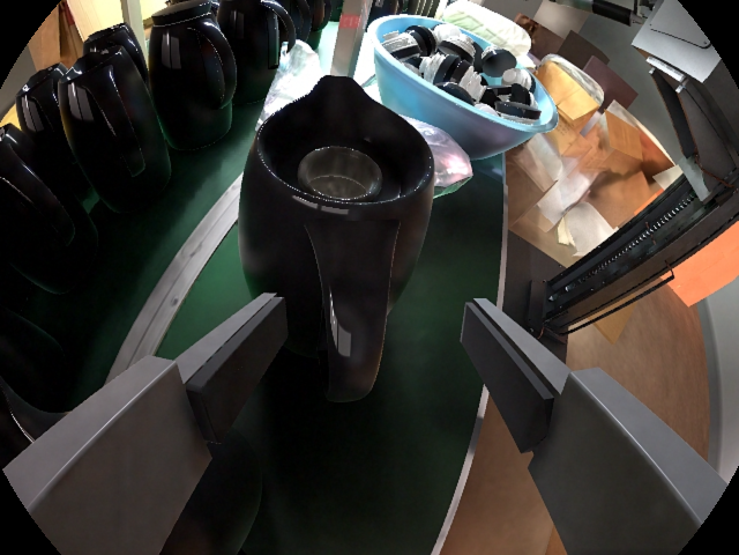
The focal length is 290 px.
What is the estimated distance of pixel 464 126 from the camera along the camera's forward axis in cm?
35.2

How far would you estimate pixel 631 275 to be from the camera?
0.460m

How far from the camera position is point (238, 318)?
0.060 meters

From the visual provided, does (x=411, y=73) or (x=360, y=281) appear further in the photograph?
(x=411, y=73)

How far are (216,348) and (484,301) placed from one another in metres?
0.067

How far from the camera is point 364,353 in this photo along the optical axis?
0.105 metres

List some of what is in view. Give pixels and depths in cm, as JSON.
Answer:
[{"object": "open kettle", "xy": [316, 245], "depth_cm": 9.7}]

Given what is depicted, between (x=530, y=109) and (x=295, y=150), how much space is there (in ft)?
1.290

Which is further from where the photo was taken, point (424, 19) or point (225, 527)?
point (424, 19)

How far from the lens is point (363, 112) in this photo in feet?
0.454

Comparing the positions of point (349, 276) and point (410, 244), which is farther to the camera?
point (410, 244)

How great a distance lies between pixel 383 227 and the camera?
0.101 metres

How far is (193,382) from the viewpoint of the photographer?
0.036 metres

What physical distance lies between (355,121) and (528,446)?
158mm

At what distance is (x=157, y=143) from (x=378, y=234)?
0.328 metres

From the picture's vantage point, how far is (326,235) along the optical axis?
0.096 metres

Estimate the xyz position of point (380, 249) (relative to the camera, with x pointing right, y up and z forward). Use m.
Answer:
(0.004, 0.010, 0.100)

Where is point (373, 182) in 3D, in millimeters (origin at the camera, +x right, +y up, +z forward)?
(2, 46, 133)
